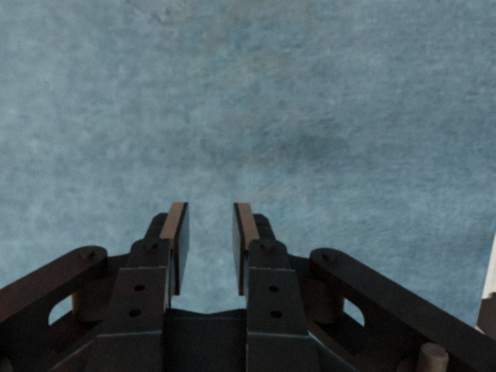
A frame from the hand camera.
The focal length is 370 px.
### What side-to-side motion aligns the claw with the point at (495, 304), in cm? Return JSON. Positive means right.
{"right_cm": 25.8}

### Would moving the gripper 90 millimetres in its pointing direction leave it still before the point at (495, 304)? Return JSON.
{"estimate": true}

